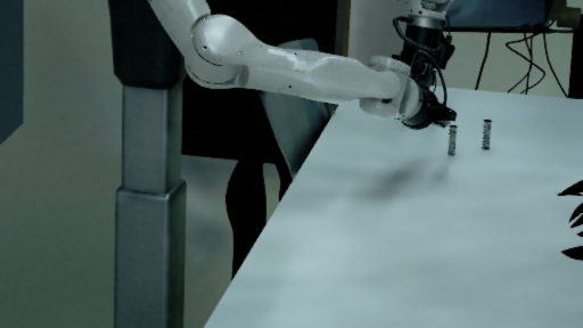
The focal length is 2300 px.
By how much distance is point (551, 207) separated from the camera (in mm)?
4203

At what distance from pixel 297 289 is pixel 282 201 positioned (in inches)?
17.24

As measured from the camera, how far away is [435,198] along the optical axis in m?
4.227

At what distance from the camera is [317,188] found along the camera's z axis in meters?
4.258

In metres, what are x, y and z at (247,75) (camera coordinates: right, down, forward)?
(-0.078, -0.158, 4.103)

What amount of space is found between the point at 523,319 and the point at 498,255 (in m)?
0.288

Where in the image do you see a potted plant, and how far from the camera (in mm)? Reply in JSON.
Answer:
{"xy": [575, 191], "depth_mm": 3553}

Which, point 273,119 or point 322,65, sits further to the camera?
point 273,119

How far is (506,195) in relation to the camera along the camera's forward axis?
426.0 cm

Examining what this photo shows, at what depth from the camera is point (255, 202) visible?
4.689 metres

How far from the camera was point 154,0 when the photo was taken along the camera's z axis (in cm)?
414.0

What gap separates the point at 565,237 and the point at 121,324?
103.0cm

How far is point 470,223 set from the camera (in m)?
4.105

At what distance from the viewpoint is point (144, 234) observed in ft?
14.974

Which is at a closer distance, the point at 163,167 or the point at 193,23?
the point at 193,23

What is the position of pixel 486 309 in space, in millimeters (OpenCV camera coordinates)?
(316, 235, 3720)

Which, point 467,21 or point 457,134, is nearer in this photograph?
point 457,134

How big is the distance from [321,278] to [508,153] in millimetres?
803
